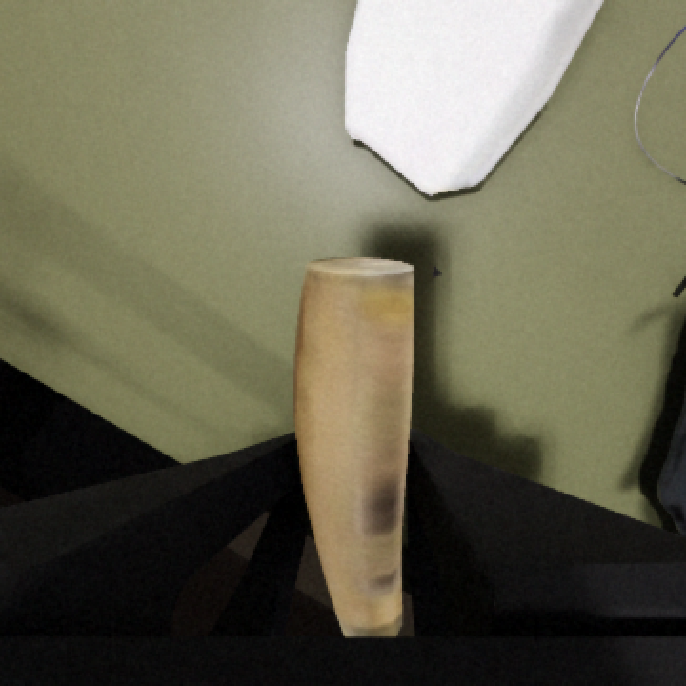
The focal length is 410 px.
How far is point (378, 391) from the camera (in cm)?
7.4
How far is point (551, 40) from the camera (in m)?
0.126
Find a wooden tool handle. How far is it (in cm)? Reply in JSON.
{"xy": [357, 351], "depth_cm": 7.0}
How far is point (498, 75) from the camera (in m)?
0.128
